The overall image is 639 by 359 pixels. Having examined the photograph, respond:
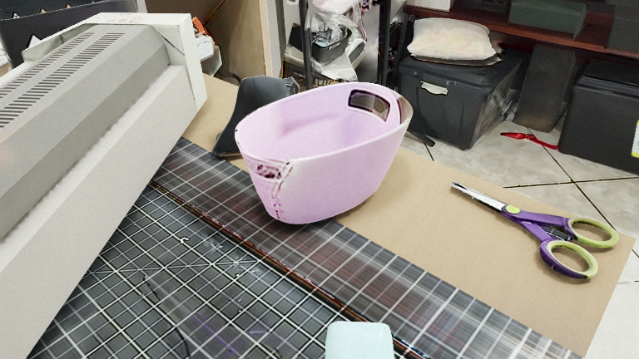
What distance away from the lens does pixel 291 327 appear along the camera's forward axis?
0.306m

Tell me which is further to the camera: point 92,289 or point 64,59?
point 64,59

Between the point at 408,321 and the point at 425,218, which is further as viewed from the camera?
the point at 425,218

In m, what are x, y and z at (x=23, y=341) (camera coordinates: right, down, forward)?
(-0.174, 0.095, 0.277)

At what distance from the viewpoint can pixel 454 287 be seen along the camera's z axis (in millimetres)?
328

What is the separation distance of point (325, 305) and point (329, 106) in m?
0.187

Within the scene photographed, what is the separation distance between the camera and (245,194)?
1.370 feet

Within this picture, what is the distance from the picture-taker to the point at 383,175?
1.288 ft

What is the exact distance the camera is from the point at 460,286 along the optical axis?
1.085 ft

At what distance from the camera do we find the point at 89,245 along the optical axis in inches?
13.26

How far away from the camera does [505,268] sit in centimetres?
34.3

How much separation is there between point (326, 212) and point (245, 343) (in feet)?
0.397

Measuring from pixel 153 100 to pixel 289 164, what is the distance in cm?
17.5

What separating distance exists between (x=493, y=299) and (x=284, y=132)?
0.213m

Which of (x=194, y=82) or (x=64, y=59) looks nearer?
(x=64, y=59)

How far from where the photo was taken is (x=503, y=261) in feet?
1.142

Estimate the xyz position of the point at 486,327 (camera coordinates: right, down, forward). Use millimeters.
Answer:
(107, 94, 301)
